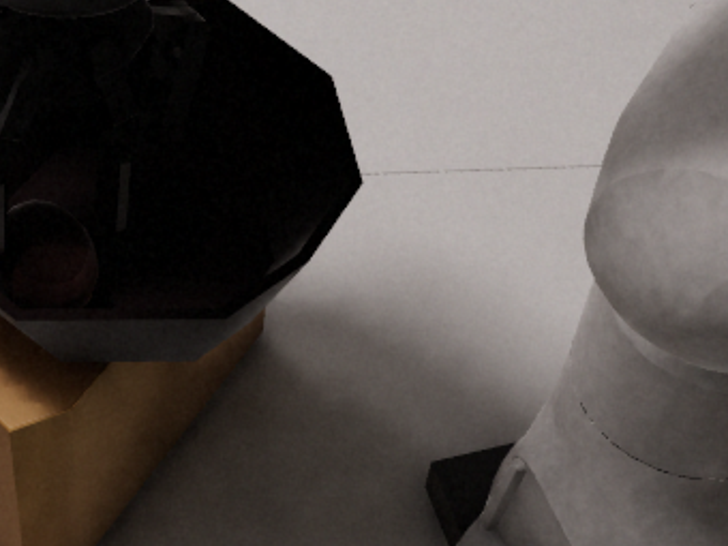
distance from camera to the surface at [161, 536] = 912 mm.
the surface at [440, 61] vs the surface at [200, 33] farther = The surface at [440, 61].
depth to the surface at [375, 283] = 1030 mm.
sensor-to-surface at [228, 174] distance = 864 mm.
